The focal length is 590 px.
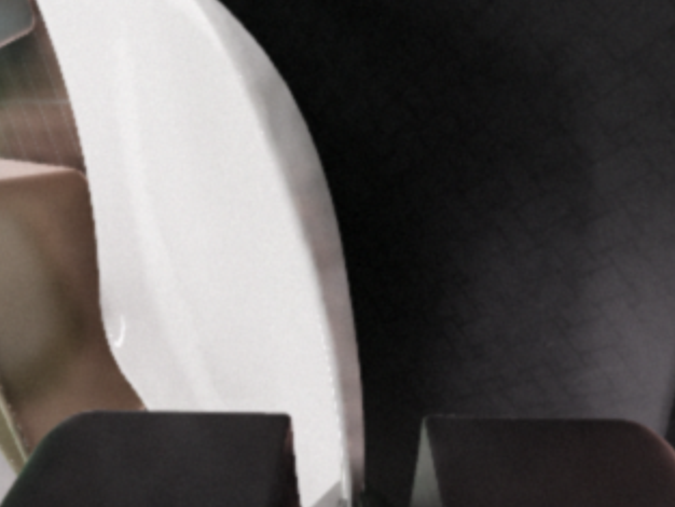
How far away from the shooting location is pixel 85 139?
0.295 metres

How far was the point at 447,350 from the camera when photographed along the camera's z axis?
18.3 cm

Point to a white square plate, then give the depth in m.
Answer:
(227,303), 0.211 m

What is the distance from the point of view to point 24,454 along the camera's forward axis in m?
0.340

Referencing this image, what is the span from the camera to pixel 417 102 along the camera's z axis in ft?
0.482

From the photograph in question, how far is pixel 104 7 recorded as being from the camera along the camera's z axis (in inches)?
9.03

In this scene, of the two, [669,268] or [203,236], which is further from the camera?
[203,236]

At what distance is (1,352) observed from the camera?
0.331 meters

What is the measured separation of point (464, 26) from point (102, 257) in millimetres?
263

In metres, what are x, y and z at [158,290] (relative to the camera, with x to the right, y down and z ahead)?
(-0.090, 0.016, 0.307)

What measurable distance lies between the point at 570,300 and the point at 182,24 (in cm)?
13.2

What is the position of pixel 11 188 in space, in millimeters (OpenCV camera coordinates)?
(-181, -38, 331)

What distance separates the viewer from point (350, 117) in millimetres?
167

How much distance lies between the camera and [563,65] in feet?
0.377

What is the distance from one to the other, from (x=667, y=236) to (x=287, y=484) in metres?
0.098

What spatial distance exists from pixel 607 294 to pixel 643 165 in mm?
33
